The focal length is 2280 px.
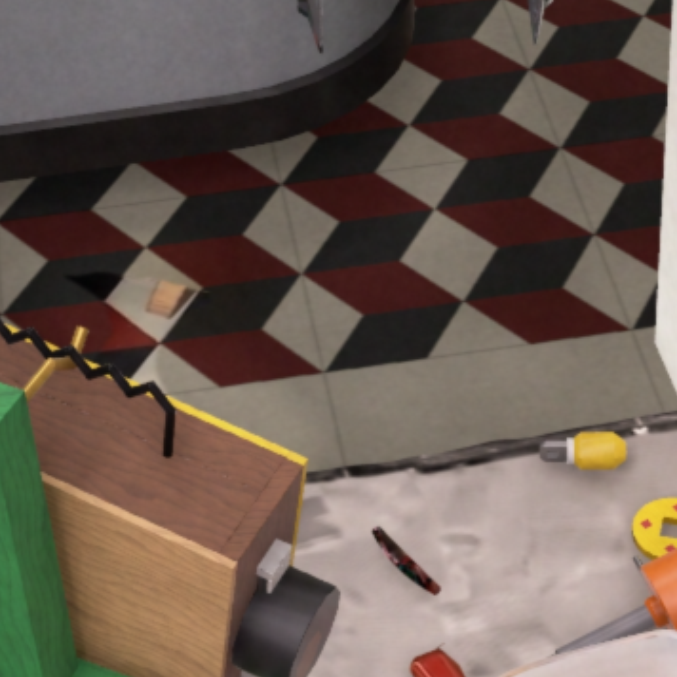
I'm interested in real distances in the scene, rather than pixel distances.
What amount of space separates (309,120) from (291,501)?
0.73 meters

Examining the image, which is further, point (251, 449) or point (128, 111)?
point (128, 111)

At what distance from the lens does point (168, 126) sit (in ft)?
5.17

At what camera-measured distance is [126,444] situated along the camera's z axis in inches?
35.55

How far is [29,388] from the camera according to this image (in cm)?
86.5

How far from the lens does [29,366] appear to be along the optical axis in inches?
36.45

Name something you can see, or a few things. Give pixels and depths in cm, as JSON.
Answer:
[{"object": "bulb", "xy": [594, 444], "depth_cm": 122.0}]

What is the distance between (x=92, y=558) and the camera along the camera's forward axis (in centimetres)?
90.5

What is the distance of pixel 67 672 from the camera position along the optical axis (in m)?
0.94

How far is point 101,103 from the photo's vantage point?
155.7 cm

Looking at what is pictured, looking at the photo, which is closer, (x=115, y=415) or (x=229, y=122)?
(x=115, y=415)

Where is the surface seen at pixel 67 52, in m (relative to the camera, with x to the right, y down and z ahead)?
(-0.181, -0.191, 1.525)

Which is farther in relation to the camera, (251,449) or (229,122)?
(229,122)

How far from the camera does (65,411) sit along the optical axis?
2.990ft

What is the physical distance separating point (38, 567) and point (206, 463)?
0.08 meters

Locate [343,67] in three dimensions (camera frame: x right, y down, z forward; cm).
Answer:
(0.3, -18.9, 159.5)

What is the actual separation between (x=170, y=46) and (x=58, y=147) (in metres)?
0.11

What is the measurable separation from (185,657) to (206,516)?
0.236 feet
